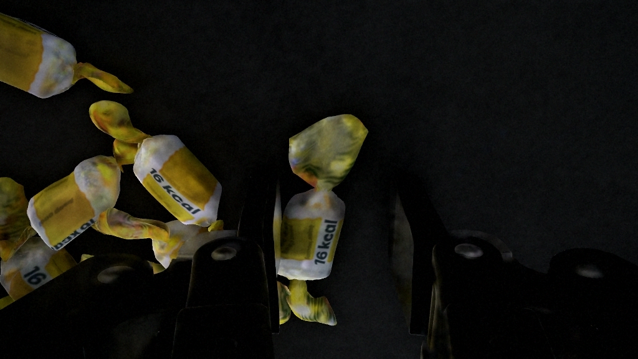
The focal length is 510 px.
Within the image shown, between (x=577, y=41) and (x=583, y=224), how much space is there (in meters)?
0.052

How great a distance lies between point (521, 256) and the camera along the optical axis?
0.150m

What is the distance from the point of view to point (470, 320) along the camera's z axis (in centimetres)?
6.5

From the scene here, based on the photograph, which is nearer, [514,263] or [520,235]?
[514,263]

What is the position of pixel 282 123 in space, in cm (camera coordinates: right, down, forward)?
(-1.0, -1.5, 13.4)

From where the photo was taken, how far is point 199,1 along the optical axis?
12.3 centimetres

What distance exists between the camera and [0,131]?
0.439 feet

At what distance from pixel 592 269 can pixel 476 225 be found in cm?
6.4

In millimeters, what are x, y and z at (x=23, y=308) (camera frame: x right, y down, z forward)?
(-44, 19, 76)

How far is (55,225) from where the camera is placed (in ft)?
0.418

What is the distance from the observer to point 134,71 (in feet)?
0.422

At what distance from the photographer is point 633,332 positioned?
7.3 centimetres

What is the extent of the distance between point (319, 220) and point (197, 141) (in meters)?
0.039

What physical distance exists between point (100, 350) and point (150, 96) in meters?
0.070

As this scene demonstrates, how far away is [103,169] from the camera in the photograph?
0.423 feet

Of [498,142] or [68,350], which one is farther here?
[498,142]

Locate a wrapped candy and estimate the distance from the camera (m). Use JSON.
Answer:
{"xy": [323, 167], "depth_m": 0.133}
